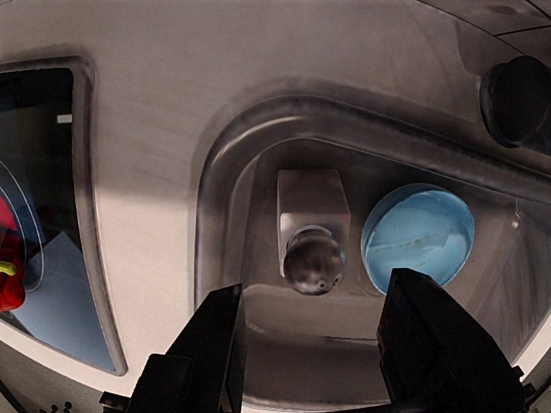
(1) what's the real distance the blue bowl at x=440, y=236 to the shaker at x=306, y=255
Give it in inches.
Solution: 5.2 in
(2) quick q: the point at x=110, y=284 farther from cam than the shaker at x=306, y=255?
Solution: Yes
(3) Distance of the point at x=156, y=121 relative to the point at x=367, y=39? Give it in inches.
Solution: 3.4 in
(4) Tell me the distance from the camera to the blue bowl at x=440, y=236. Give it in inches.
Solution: 7.0 in
